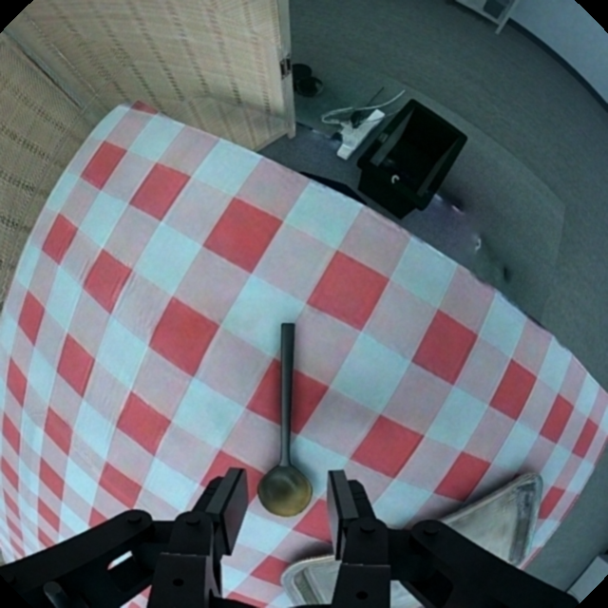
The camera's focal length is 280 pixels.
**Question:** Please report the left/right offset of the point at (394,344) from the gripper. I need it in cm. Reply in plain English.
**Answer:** To line the gripper up with the point at (394,344), it needs to move 7 centimetres right.

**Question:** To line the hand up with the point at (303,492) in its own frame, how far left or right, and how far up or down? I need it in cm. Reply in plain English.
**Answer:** The sideways and vertical offset from the gripper's axis to the point at (303,492) is 1 centimetre right and 4 centimetres down.

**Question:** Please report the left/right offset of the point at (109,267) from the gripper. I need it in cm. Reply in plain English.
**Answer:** To line the gripper up with the point at (109,267), it needs to move 14 centimetres left.

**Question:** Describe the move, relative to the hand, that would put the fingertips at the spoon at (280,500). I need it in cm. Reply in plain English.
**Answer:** The hand-frame displacement from the fingertips to the spoon is 1 centimetre left, 5 centimetres down and 6 centimetres forward.

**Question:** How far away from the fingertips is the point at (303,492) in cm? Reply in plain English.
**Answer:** The point at (303,492) is located 8 centimetres from the end effector's fingertips.

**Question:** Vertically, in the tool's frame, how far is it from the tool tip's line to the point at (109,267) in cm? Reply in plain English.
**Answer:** In the wrist camera image, the vertical offset of the point at (109,267) from the gripper's pointing line is 11 centimetres up.

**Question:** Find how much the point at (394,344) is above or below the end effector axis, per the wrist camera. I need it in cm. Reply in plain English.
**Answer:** In the wrist camera image, the vertical offset of the point at (394,344) from the gripper's pointing line is 6 centimetres up.

